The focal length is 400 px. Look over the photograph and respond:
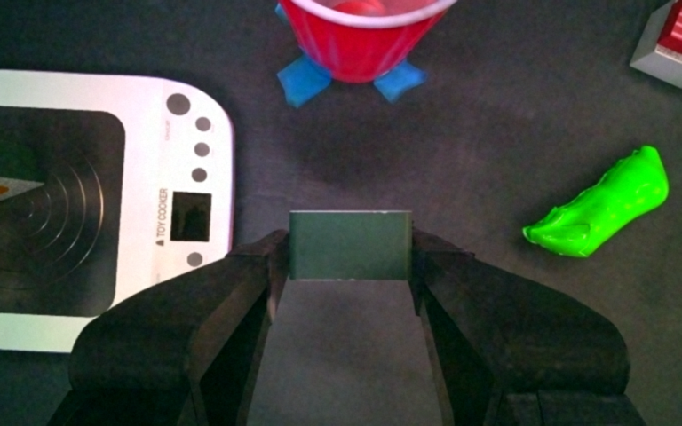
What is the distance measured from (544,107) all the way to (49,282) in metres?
0.310

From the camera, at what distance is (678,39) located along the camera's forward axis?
0.729 ft

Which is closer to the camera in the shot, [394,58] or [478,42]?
[394,58]

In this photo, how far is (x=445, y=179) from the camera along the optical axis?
0.253 meters

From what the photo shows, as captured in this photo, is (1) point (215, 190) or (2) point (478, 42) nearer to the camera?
(1) point (215, 190)

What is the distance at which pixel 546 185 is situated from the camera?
0.253m

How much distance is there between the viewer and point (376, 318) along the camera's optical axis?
251 mm

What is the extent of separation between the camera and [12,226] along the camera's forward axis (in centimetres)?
21.9

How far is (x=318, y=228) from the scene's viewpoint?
119 mm

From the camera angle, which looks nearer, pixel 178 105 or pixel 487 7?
pixel 178 105

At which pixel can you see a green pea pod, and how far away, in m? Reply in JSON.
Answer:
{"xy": [625, 186], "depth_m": 0.221}

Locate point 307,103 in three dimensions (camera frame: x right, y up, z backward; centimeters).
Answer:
(-2.1, 7.0, -25.4)

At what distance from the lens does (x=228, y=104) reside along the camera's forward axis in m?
0.254

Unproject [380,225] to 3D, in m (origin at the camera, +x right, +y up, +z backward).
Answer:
(0.012, -0.004, -0.119)

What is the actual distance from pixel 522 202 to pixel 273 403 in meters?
0.201

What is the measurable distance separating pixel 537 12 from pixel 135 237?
0.280m

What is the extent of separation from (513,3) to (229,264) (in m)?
0.253

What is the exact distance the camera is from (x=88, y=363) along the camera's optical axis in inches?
2.52
